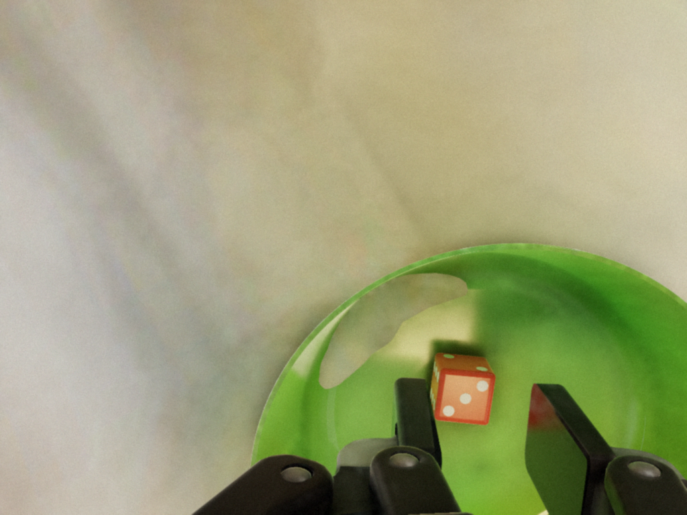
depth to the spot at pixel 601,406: 21.0 cm
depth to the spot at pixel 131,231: 18.6 cm
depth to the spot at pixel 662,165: 20.2 cm
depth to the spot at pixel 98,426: 19.4 cm
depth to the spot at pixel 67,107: 18.1 cm
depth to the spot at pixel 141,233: 18.7 cm
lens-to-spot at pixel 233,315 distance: 19.6 cm
